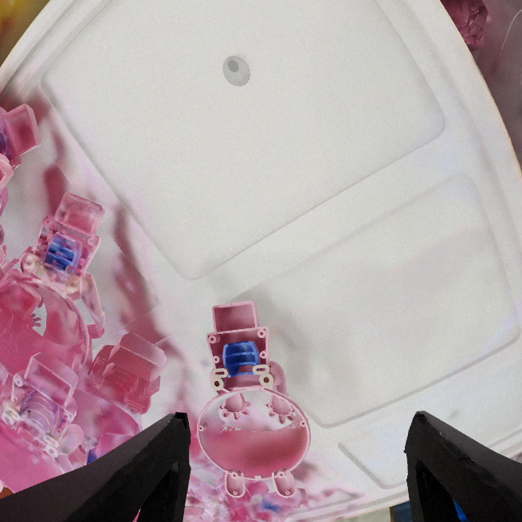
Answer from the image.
Vertical direction from the gripper's centerline to the spot at pixel (233, 55) in wrist view	up
Vertical direction from the gripper's centerline to the spot at pixel (108, 9) in wrist view	up
Vertical direction from the gripper's centerline to the spot at pixel (372, 476) in wrist view	down
approach-axis distance from the fingertips to the spot at pixel (372, 476) (inches)	4.8
hand lateral shift for the spot at pixel (233, 55) (inches; positive means right)	-1.1
axial distance tip to the spot at pixel (108, 9) (inches)	3.2
the spot at pixel (372, 476) left-right offset from the fingertips (inches; positive means right)	2.6
